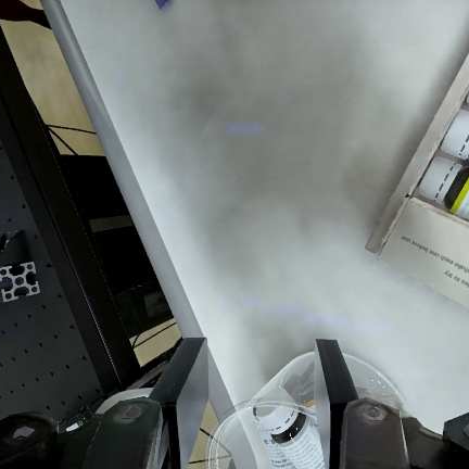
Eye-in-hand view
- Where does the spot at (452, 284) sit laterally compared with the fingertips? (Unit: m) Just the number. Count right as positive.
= 0.092
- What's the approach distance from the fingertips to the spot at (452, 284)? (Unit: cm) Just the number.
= 6.4
